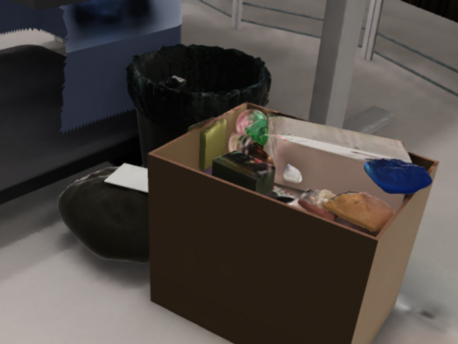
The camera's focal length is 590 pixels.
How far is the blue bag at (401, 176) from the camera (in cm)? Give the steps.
Real size ~ 7.9 cm
Opposite edges: (367, 174), (431, 178)
Size in pixels = sqrt((431 - 367)**2 + (178 - 174)**2) = 64 px
Distance = focal length * real size / size in pixels = 590 * 7.9 / 64 = 72.8 cm
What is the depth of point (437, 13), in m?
1.678
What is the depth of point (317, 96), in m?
1.315
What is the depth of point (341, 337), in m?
0.767
